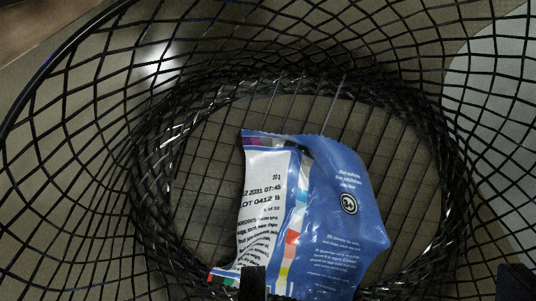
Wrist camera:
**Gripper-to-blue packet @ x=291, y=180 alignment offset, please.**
Left 0.023 m; up 0.014 m.

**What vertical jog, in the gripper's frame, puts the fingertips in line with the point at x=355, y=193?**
Up 0.011 m.

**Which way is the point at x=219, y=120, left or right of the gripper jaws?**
Left.

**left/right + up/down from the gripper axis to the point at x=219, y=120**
Left 0.055 m; up 0.039 m.

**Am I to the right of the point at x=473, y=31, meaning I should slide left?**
No.

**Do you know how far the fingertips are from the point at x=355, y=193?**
0.068 m.

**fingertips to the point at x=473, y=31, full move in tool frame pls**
Right 0.056 m; up 0.078 m; forward 0.090 m.

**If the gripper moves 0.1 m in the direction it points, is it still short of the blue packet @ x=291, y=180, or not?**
No.

